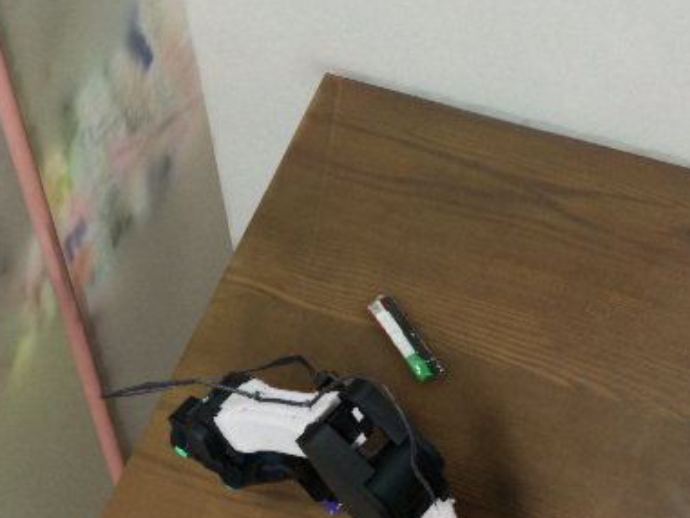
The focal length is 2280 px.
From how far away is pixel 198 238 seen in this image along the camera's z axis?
3.375 m

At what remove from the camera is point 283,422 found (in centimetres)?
224.2

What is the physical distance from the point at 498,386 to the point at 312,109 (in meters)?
0.483

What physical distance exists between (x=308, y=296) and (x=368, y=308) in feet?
0.262

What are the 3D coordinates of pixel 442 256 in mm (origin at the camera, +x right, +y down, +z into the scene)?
(119, -3, 2785)

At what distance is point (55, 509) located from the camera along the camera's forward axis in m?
3.098

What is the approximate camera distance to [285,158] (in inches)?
113.76

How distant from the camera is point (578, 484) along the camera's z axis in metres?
2.591

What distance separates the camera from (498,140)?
2882 mm

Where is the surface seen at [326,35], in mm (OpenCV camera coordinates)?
(-24, -297, 3024)

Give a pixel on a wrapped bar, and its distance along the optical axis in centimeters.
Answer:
(386, 316), 271.8 centimeters

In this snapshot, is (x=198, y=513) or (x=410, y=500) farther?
(x=198, y=513)

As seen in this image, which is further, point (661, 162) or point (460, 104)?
point (460, 104)

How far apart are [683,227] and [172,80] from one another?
2.463 feet

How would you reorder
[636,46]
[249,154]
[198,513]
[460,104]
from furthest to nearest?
[249,154], [460,104], [636,46], [198,513]

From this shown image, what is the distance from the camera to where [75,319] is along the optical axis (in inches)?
115.91

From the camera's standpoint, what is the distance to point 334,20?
2.993 meters

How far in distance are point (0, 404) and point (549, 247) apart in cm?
70.5
